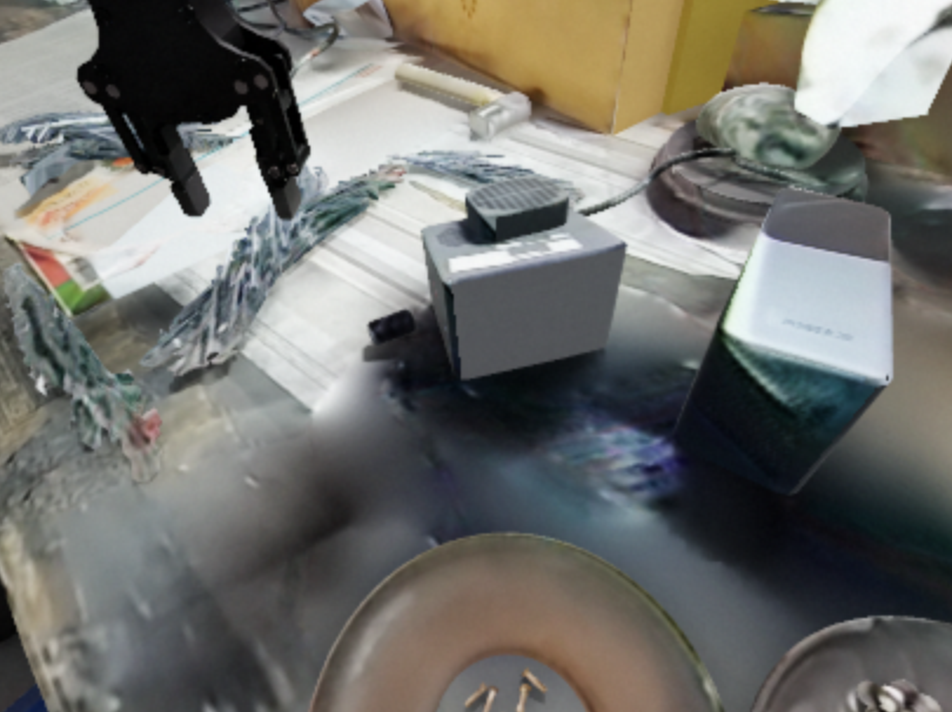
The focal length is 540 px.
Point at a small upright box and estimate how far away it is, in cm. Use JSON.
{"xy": [755, 424], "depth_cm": 18.8}
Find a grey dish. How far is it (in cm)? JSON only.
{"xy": [821, 692], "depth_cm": 15.5}
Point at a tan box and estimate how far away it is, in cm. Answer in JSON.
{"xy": [506, 22], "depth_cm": 42.3}
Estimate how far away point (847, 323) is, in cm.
17.2
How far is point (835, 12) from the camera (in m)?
0.279
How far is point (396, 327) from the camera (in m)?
0.261
